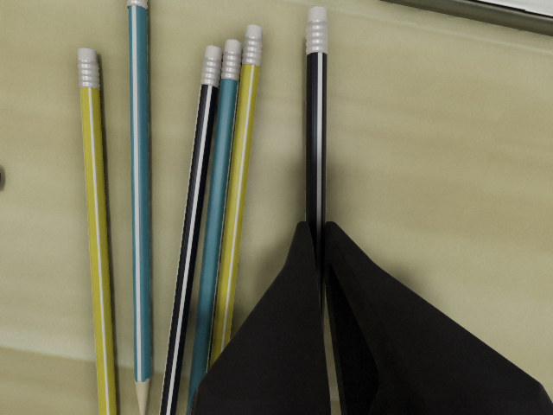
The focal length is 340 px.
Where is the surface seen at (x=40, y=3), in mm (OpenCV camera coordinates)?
(-94, -81, 136)

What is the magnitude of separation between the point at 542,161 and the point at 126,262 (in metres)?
0.182

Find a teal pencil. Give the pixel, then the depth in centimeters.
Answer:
[143,240], 14.0 centimeters

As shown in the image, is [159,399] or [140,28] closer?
[140,28]

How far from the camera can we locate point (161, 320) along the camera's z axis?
0.491 ft

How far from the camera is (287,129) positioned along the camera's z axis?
5.58 inches

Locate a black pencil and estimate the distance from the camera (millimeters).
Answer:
(317, 75), 114 millimeters

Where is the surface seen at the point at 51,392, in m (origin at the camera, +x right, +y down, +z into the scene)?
(-0.101, 0.082, 0.153)

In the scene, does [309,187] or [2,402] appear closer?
[309,187]

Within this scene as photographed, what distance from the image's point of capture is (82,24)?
137 millimetres

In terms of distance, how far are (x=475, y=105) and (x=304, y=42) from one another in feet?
0.246

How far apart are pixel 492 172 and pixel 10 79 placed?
203 millimetres

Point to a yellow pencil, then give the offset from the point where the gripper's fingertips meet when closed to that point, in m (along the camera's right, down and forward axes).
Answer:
(242, 171), offset (-0.028, -0.024, 0.014)

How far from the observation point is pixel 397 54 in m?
0.139

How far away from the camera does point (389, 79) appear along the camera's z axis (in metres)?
0.140

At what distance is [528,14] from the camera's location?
0.415ft

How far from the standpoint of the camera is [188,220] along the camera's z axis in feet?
0.453

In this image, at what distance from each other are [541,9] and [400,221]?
92mm

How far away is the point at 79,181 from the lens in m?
0.143
